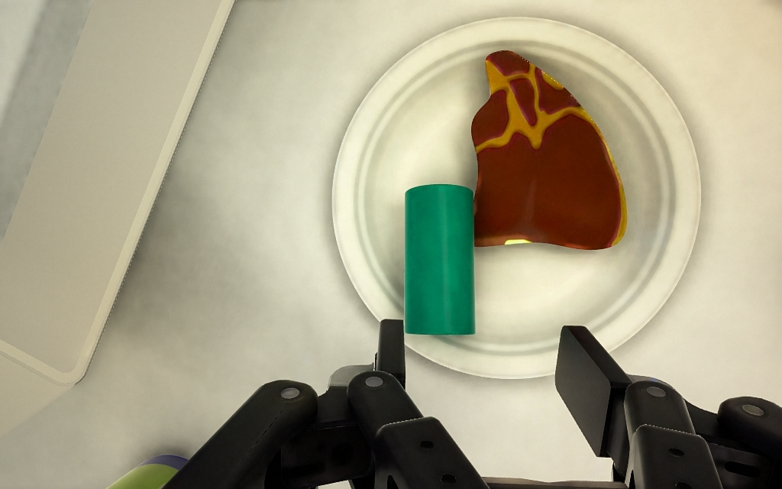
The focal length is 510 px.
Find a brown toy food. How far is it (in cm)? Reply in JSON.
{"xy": [553, 157], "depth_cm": 21.3}
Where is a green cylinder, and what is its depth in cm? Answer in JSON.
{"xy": [426, 286], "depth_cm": 20.1}
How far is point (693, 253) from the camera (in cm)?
22.2
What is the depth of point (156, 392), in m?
0.261
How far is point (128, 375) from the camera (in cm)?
26.3
